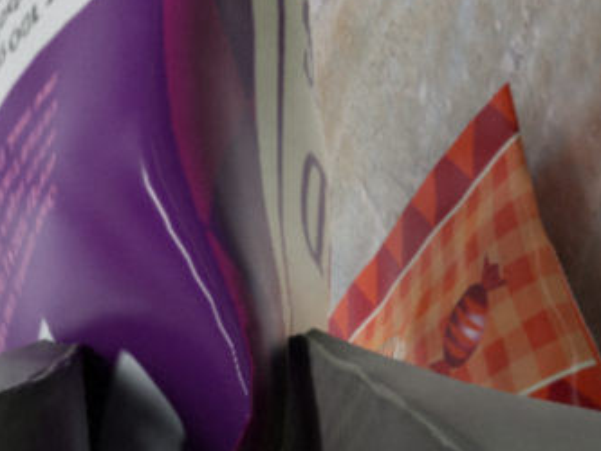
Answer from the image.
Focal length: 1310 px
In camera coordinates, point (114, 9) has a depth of 87 millimeters.
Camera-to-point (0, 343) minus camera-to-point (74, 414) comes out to 22 millimeters.
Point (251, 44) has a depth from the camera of 92 millimeters.
